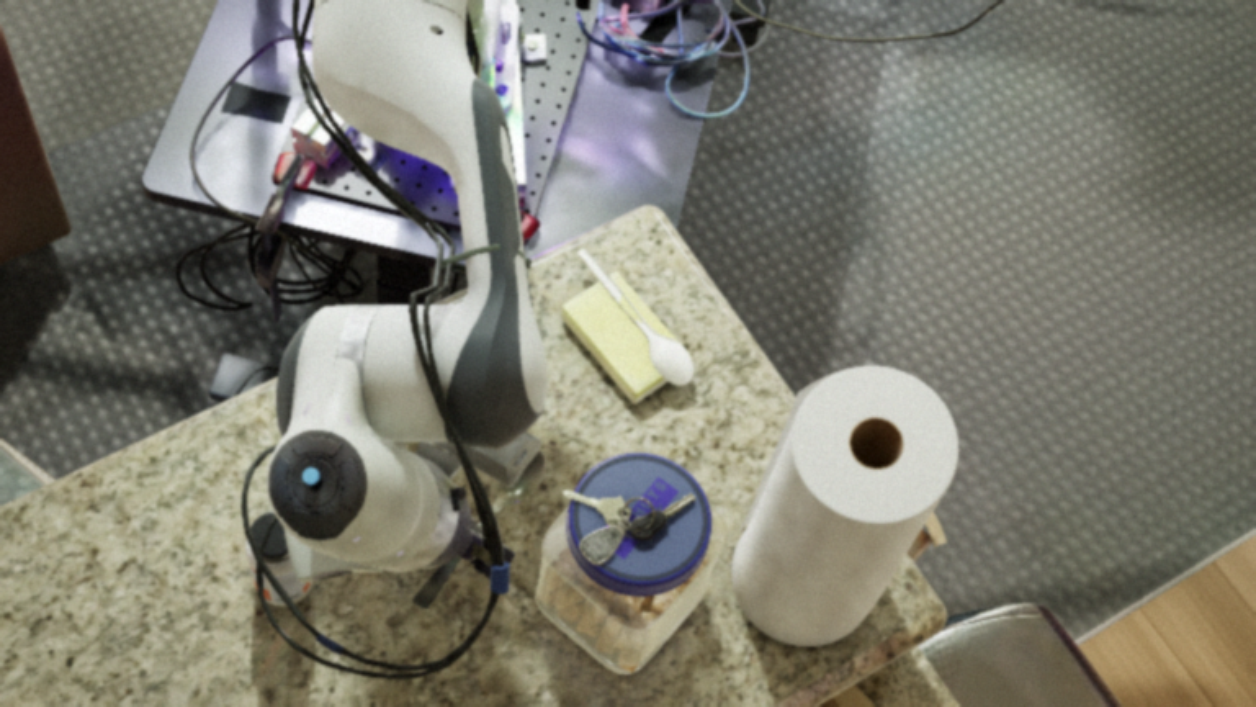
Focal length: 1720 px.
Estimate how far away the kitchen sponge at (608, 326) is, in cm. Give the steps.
Physical size ≈ 11.8 cm
Opposite edges: (580, 293), (659, 387)
Size in the image = √((659 - 580)² + (387 - 293)²) = 123 px
Distance = focal length × physical size / size in the image = 1720 × 11.8 / 123 = 165.0 cm
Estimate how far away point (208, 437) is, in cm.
154.5
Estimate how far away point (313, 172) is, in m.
1.938
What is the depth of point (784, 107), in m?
2.991
